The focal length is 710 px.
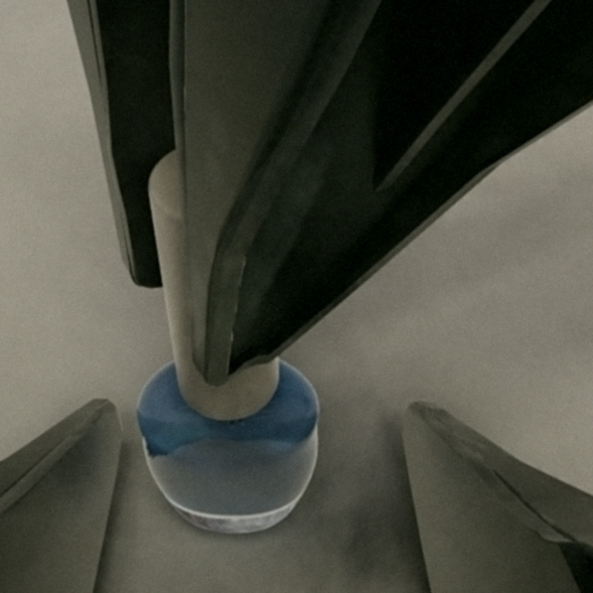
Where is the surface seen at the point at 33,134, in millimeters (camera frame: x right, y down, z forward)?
(-86, -53, 231)

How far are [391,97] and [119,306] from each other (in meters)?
0.13

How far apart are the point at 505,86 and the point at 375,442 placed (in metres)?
0.10

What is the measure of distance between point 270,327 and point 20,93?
193mm

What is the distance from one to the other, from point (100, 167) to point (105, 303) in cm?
5.6

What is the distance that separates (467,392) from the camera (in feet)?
0.56

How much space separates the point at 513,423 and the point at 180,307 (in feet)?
0.33

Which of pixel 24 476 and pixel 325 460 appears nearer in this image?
pixel 24 476

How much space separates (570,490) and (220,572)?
0.250 ft

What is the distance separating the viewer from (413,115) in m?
0.07

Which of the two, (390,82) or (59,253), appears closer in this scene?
(390,82)

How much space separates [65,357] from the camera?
17.5 centimetres

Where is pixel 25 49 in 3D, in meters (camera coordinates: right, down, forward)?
(-0.101, -0.092, 0.263)

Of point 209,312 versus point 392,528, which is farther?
point 392,528

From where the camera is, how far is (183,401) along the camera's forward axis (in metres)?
0.12

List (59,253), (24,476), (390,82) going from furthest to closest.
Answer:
(59,253)
(24,476)
(390,82)

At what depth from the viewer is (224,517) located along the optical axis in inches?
5.39

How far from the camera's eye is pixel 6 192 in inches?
8.38

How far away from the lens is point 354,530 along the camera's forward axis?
149mm

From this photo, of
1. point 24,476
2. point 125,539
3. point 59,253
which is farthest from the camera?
point 59,253

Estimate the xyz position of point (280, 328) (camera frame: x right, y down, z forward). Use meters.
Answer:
(-0.002, 0.004, 0.095)

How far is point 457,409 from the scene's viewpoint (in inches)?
6.61

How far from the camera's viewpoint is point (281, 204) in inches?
2.96
